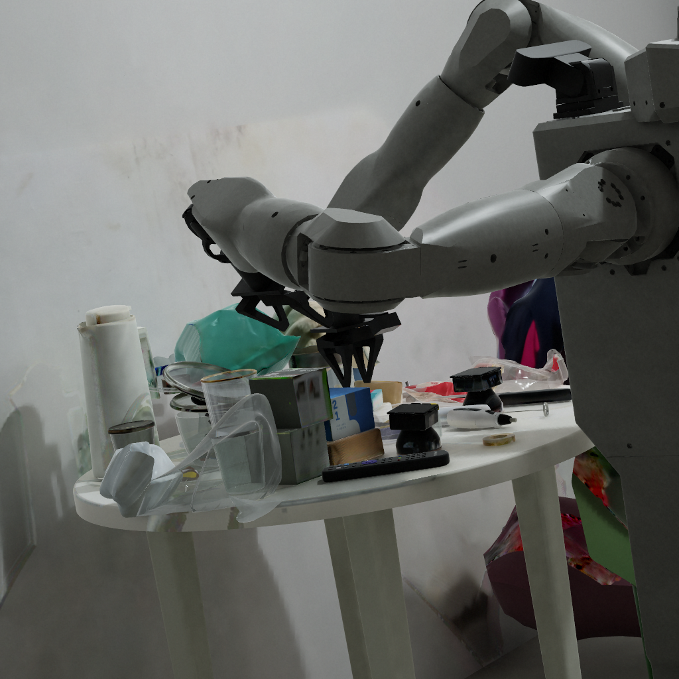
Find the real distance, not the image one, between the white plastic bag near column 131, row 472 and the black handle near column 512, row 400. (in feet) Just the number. 2.5
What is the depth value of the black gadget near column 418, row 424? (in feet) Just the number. 10.6
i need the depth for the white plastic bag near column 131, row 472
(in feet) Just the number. 10.0
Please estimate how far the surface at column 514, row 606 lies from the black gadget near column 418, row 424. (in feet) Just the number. 3.7
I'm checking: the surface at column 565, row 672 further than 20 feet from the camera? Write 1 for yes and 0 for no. 0
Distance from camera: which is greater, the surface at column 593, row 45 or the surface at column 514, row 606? surface at column 514, row 606
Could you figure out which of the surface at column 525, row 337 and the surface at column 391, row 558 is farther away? surface at column 525, row 337
